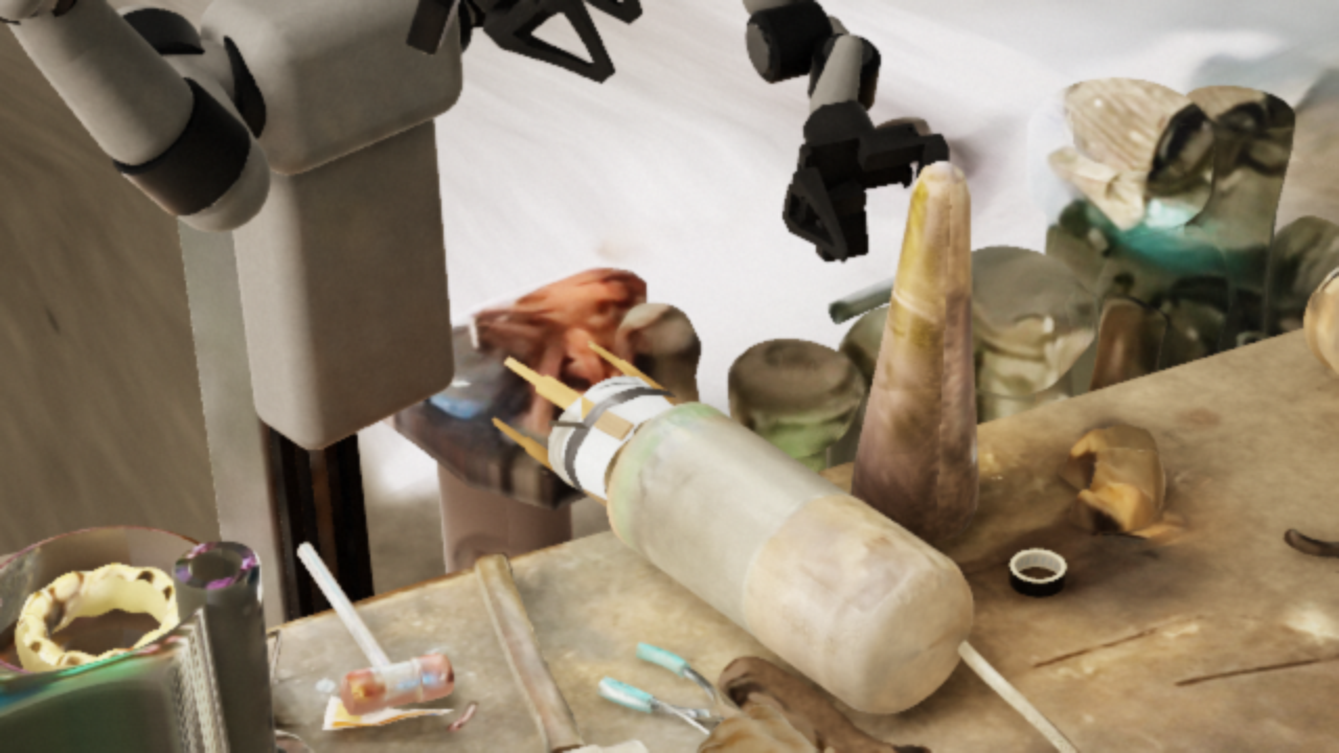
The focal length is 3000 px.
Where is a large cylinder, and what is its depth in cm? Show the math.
Location: (733, 492)
Edge pixels: (619, 445), (953, 668)
Size in pixels = √((953 − 619)² + (668 − 445)²) = 402 px
True size ≈ 32.9 cm
Depth = focal length × true size ÷ size in pixels = 3000 × 32.9 ÷ 402 = 245.5 cm
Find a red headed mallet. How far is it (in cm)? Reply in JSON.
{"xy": [379, 678], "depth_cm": 227.2}
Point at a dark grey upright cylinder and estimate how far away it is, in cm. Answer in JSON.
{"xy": [239, 674], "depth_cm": 198.7}
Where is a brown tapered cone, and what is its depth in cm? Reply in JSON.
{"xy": [923, 463], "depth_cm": 241.9}
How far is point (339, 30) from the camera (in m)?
2.357
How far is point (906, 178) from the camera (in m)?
2.503
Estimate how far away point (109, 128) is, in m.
2.182
